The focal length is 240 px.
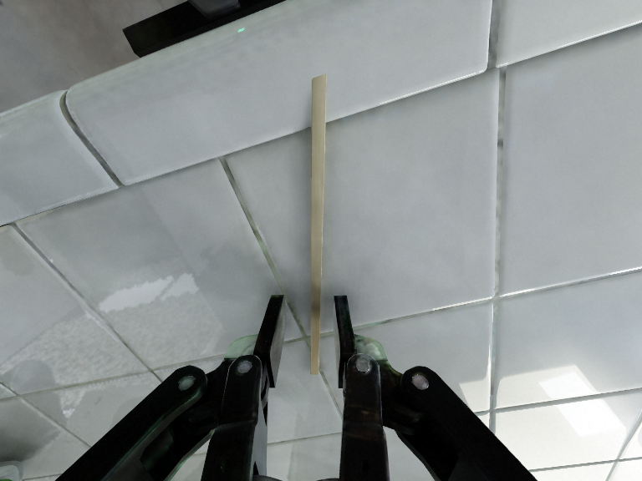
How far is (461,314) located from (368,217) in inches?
3.32

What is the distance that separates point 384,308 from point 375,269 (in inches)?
1.10

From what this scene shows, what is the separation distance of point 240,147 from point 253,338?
0.08 m

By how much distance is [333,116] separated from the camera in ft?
0.31

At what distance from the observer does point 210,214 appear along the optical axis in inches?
4.46

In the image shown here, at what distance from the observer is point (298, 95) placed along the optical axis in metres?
0.09

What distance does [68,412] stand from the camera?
187mm

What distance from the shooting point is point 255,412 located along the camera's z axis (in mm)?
72

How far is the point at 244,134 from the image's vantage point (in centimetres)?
9.6

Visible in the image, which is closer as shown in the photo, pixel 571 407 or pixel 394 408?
pixel 394 408

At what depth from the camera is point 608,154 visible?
0.10 m

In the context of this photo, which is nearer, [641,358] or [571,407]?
[641,358]

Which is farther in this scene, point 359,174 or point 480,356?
point 480,356

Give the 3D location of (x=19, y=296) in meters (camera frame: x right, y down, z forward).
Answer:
(-0.170, 0.031, 0.136)

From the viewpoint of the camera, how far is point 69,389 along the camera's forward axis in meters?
0.17

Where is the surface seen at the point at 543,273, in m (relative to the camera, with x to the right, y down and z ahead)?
(0.117, 0.017, 0.127)

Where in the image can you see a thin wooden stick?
(317, 167)

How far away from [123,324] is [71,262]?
0.147ft
